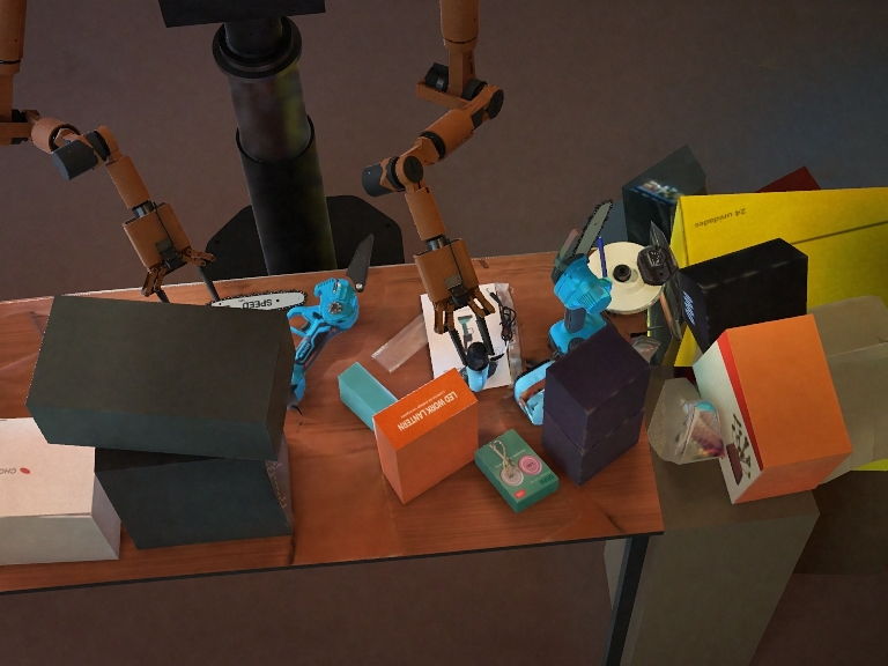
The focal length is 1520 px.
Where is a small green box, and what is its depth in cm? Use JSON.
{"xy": [533, 483], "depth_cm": 257.3}
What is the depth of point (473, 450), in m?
2.616
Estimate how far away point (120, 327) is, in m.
2.274
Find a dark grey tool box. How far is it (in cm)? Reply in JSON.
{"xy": [108, 376], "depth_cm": 223.3}
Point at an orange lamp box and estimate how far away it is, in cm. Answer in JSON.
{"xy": [449, 428], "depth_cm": 248.5}
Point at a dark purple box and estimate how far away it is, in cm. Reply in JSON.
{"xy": [591, 383], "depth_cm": 240.7}
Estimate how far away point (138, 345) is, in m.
2.257
